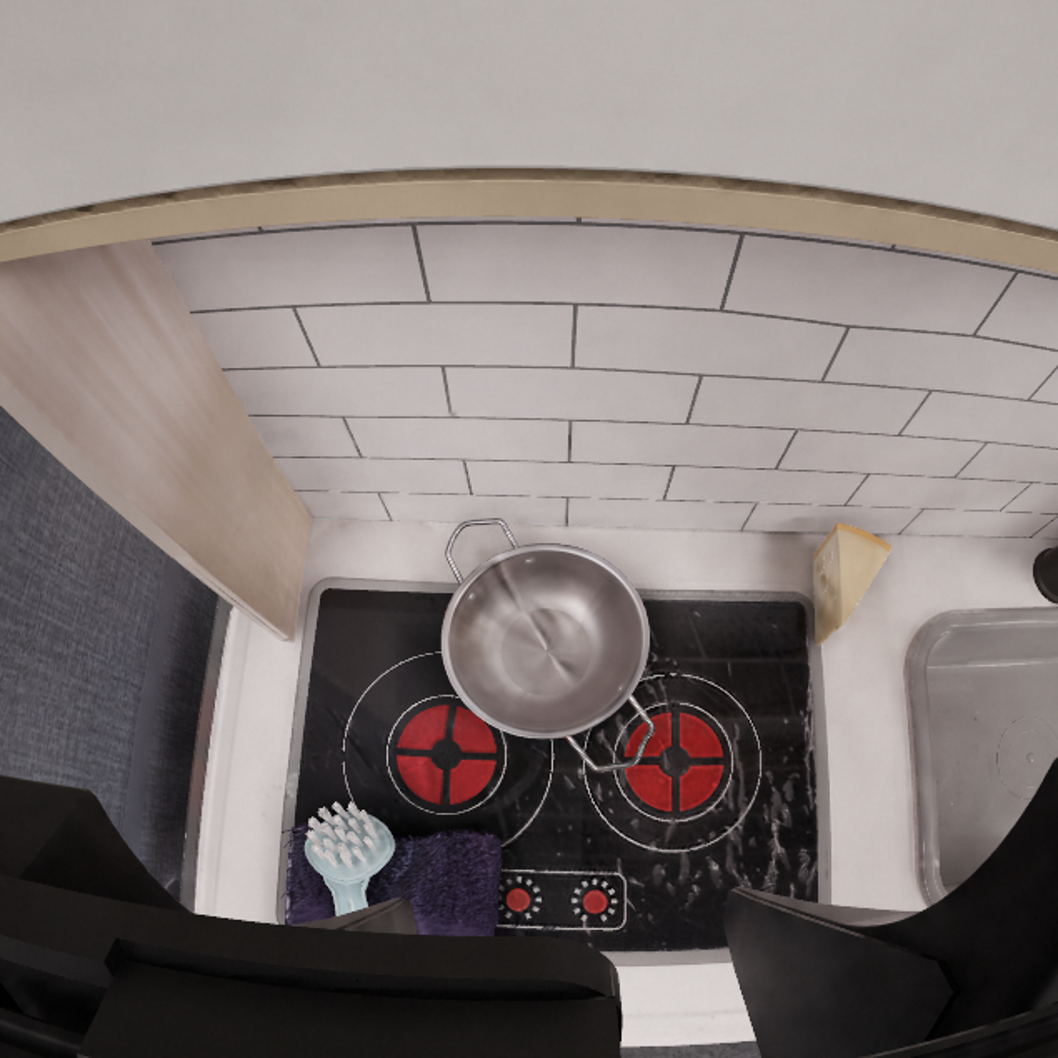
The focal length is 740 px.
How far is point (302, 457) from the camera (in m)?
0.346
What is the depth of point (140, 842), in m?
0.401
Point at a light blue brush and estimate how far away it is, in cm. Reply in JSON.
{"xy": [357, 842], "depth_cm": 30.5}
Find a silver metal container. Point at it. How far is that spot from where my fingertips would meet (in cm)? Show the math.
Where the fingertips would meet: at (570, 913), depth ~ 14.4 cm
Silver metal container: at (562, 618), depth ~ 38.4 cm
Ahead = object depth - fingertip depth = 38.4 - 14.4 = 24.0 cm
Right of the fingertips ~ 0.3 cm
Down from the fingertips ~ -3.3 cm
Straight-line distance = sqrt(ahead**2 + right**2 + down**2) = sqrt(24.0**2 + 0.3**2 + (-3.3)**2) = 24.2 cm
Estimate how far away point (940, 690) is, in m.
0.431
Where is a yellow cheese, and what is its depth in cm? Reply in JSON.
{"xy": [835, 597], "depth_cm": 35.6}
